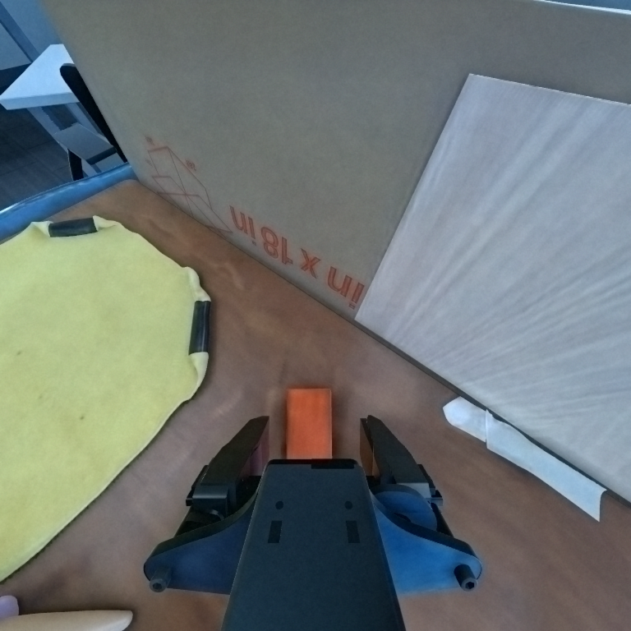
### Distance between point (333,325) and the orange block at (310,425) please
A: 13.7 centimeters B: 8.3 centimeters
B

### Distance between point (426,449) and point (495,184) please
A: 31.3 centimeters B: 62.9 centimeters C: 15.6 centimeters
C

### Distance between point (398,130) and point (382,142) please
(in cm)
0.8 centimeters.

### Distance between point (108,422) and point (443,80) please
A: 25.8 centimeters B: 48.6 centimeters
A

